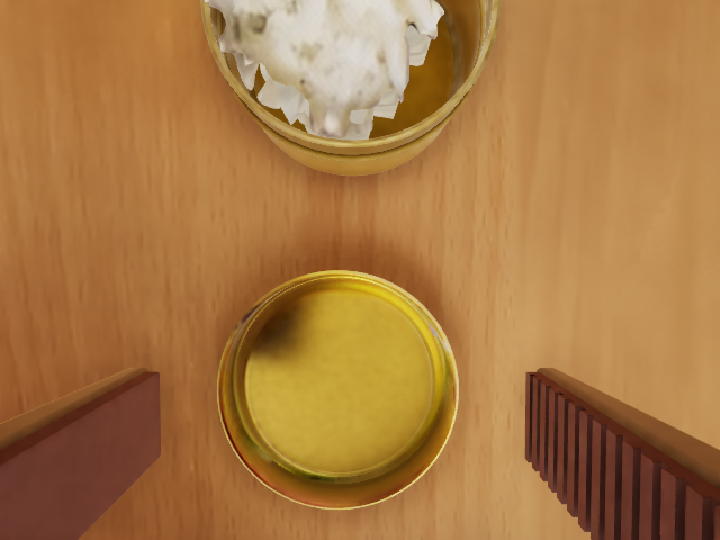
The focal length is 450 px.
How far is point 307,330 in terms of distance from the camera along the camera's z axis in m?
0.129

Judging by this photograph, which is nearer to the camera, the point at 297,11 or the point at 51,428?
the point at 51,428

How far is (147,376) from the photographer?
0.312 ft

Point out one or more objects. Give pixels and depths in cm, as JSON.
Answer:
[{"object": "white wax", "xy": [280, 43], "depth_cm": 10.1}, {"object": "gold lid", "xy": [325, 416], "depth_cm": 13.0}]

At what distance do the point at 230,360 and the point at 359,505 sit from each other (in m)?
0.053

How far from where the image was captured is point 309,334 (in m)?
0.129

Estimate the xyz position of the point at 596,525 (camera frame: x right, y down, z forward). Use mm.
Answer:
(37, 40, 69)

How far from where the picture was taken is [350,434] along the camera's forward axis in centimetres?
13.0

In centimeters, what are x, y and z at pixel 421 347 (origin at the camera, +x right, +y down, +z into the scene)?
(1.8, 2.2, 12.9)

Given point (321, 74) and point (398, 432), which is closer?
point (321, 74)

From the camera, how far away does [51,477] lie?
64 millimetres

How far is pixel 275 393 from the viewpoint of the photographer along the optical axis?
0.425 ft

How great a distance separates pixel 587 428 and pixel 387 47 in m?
0.086

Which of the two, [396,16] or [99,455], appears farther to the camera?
[396,16]

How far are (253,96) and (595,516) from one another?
12.4 centimetres

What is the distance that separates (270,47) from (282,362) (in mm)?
82

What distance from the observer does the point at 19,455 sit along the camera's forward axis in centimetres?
5.9

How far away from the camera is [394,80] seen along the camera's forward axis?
0.333 ft
